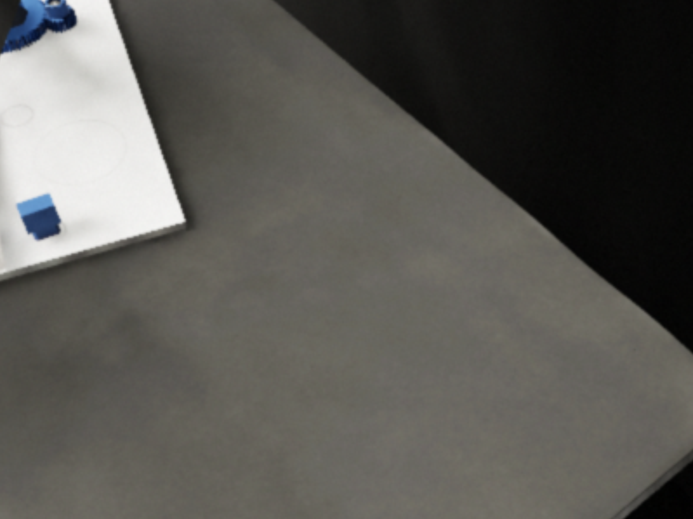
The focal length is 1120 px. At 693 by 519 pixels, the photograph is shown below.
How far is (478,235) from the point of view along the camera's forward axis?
71.3cm

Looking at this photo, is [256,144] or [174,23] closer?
[256,144]

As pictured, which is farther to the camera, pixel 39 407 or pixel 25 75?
pixel 25 75

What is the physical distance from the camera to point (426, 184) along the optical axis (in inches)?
29.34

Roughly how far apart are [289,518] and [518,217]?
0.823 feet

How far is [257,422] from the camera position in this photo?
635 millimetres

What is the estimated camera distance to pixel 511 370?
64.4cm

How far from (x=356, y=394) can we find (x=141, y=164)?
0.235 meters

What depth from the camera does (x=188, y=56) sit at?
0.846 meters

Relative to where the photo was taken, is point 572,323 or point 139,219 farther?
point 139,219

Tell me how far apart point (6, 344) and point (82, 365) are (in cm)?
5.0

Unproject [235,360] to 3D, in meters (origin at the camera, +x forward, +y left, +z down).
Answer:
(0.664, 0.064, 0.059)

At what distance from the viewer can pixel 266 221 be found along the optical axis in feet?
2.407

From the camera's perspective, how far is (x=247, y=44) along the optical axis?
85.1 cm

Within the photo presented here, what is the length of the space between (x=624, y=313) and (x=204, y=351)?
25.3cm

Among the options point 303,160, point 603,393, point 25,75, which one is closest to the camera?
point 603,393

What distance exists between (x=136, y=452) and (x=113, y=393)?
4.3 centimetres

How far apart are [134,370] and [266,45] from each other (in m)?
0.297

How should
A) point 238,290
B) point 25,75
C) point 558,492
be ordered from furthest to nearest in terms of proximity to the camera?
1. point 25,75
2. point 238,290
3. point 558,492

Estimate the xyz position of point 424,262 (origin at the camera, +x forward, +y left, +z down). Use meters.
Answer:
(0.702, -0.049, 0.002)

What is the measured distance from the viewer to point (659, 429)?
61.1 cm

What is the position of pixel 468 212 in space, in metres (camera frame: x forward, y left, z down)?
(0.727, -0.079, -0.031)

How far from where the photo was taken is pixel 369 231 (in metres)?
0.722
